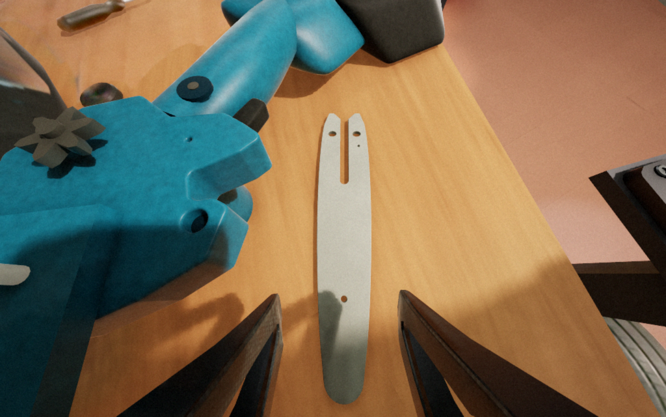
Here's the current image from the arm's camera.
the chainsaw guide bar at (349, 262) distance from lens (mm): 134
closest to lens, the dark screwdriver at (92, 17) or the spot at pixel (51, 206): spot at pixel (51, 206)
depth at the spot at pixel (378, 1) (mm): 161
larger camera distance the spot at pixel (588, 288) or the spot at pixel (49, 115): spot at pixel (588, 288)
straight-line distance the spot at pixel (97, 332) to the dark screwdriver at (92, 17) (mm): 337
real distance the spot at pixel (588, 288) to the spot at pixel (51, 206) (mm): 385
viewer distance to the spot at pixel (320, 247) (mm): 137
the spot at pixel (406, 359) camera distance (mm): 77
